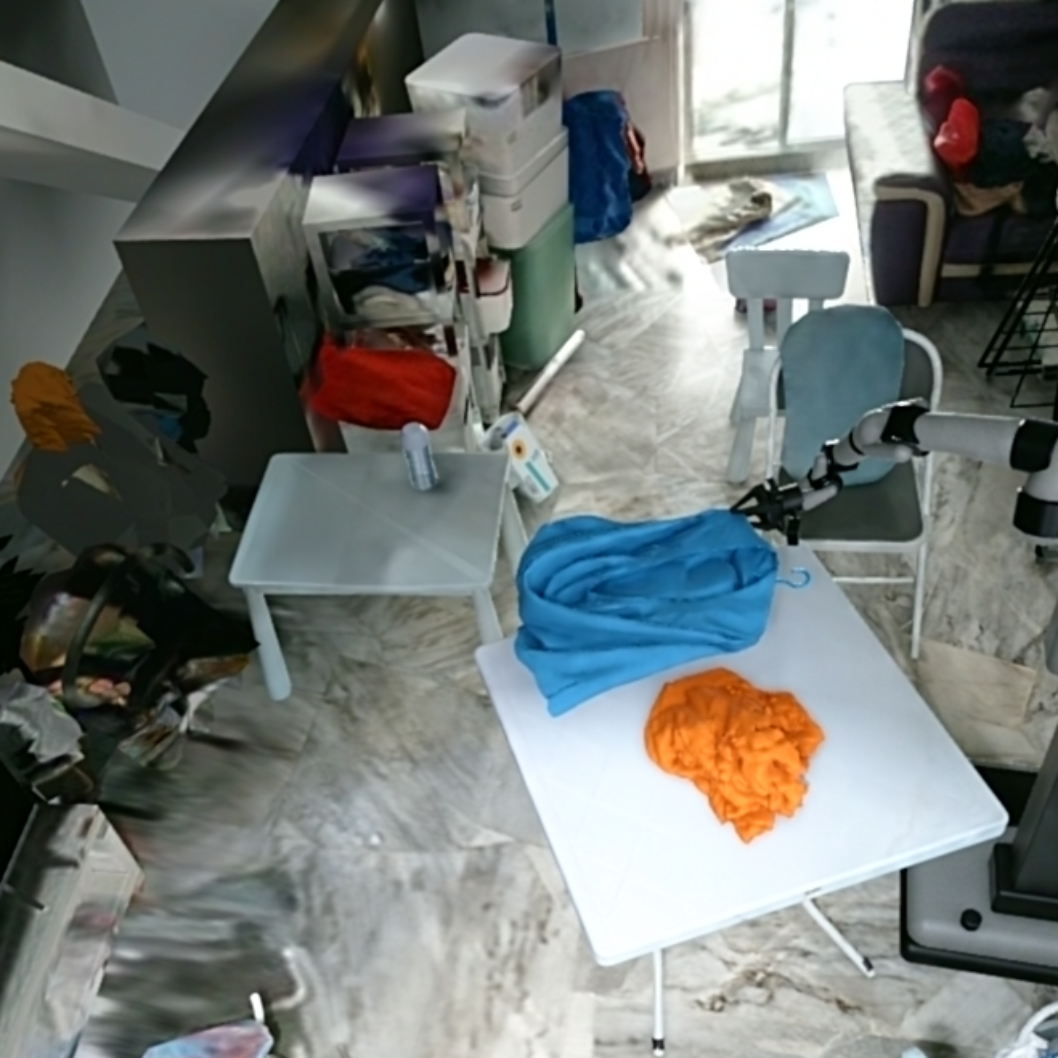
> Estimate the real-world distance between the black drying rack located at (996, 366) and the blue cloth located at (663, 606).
218 cm
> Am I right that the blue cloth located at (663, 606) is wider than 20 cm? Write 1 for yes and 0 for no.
1
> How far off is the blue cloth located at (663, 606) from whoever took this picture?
230 cm
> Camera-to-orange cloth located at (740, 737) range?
211 cm
